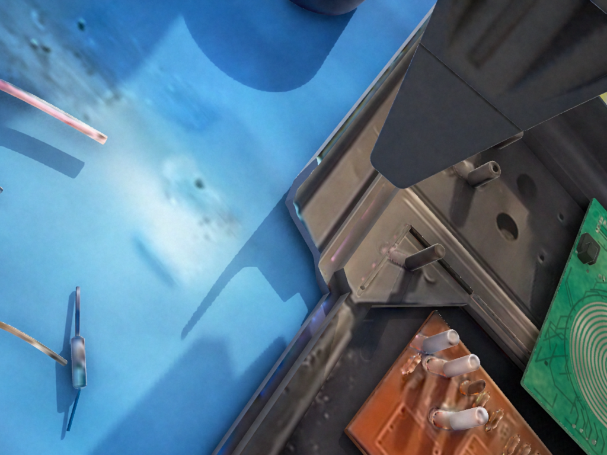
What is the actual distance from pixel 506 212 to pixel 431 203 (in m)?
0.04

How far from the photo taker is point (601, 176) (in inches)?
14.85

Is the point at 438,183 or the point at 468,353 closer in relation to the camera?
the point at 468,353

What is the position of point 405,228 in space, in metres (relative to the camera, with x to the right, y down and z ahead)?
(0.032, 0.000, 0.305)

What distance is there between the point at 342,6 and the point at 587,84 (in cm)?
15.3

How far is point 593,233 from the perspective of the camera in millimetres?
359

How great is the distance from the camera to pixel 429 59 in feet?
0.67

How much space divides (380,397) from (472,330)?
0.05 metres

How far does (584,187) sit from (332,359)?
0.482 ft

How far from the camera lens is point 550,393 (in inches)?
12.25

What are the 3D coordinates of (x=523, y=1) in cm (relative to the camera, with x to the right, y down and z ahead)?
(4.3, -4.4, 19.3)

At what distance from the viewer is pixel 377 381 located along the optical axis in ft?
0.93

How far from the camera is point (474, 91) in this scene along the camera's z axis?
202mm

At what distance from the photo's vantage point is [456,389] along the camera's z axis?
29.7cm

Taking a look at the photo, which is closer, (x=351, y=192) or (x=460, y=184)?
(x=351, y=192)

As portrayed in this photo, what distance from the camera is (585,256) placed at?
346mm

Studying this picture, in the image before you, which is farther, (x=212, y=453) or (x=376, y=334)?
(x=376, y=334)
